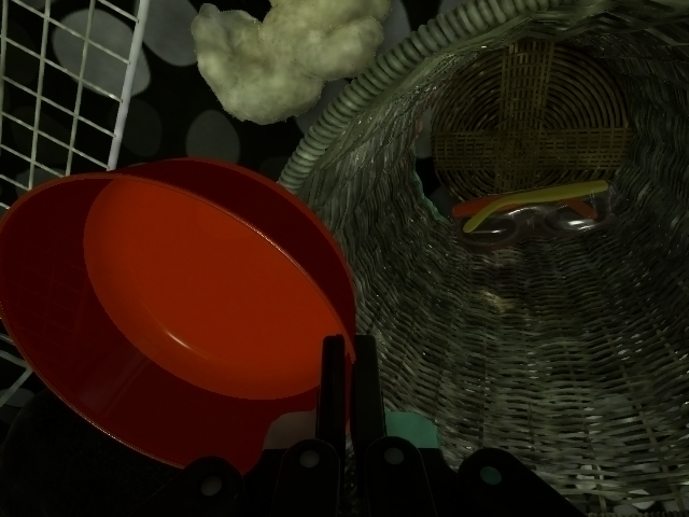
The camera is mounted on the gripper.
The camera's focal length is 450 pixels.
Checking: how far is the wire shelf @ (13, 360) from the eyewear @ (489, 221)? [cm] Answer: 47 centimetres
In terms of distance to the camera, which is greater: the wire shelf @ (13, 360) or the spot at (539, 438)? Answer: The wire shelf @ (13, 360)
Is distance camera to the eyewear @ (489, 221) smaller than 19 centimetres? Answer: No
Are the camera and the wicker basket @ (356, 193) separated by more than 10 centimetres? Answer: Yes
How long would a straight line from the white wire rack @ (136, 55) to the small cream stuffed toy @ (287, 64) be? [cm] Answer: 12 centimetres
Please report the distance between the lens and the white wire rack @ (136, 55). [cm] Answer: 28 centimetres
